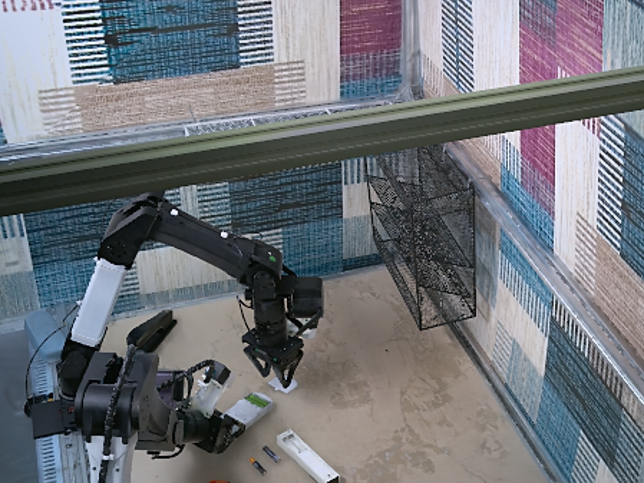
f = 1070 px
**Please estimate how far the white wide remote control at <238, 412> lies from the white rectangular casing at <316, 470>. (in m)**
0.22

**Give me the range from the camera to the point at <108, 391>. (in m)**
1.49

**Range to the white rectangular casing at <316, 470>? (in m)**
1.85

**Distance of the point at <108, 391> relative to the point at <116, 371>? (in m)**
0.07

**Tell me which of the point at <48, 166> and the white wide remote control at <238, 412> sits nearer to the lens.**
point at <48, 166>

**How far is the point at <273, 427> away from the point at <248, 275>? (in m)**
0.30

**Would you say the point at <365, 321> or the point at <248, 275> is farther from the camera?**
point at <365, 321>

